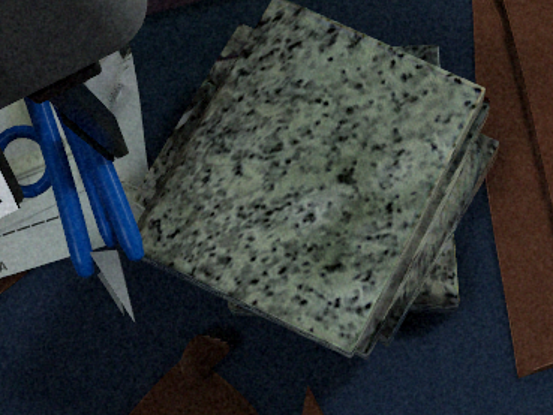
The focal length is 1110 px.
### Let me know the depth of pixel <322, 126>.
516 mm

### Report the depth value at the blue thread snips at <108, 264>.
467 mm

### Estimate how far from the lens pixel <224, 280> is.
499 mm

